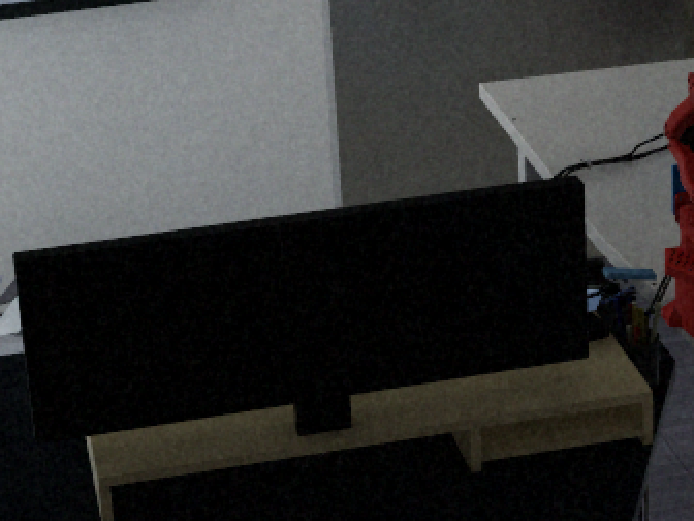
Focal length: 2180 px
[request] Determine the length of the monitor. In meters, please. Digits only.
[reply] 0.62
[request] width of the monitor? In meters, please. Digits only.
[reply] 0.25
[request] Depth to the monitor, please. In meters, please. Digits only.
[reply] 2.38
